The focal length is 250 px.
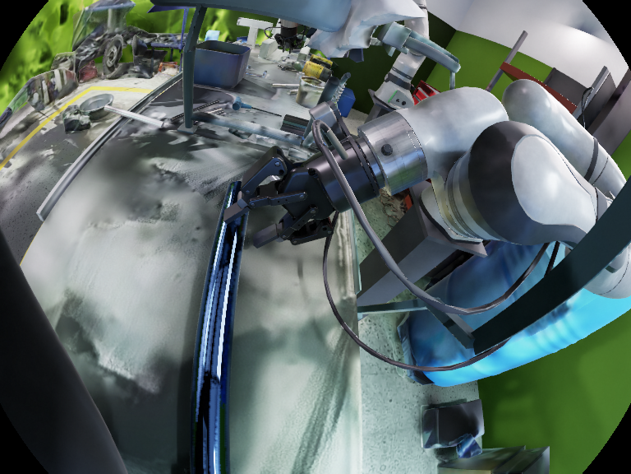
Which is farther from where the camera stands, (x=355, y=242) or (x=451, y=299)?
(x=451, y=299)

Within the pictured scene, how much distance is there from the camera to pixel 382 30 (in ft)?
0.735

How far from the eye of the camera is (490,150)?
13.7 centimetres

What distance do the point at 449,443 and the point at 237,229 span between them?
1.333 m

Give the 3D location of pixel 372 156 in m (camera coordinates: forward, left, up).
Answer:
(0.237, -0.058, 0.082)

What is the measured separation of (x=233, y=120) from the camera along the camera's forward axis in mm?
443

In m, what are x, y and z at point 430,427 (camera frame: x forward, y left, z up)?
(0.840, -0.556, -0.916)

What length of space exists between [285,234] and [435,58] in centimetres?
30.6

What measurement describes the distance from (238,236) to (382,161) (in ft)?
0.637

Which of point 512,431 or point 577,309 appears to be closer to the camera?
point 577,309

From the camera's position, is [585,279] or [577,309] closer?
[585,279]

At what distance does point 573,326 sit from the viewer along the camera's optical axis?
0.415 meters

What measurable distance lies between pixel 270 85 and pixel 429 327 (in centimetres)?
115.0

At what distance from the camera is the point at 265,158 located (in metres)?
0.239

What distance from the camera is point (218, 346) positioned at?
215mm

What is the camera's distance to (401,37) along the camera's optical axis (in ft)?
0.694

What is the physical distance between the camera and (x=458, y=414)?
0.867 metres
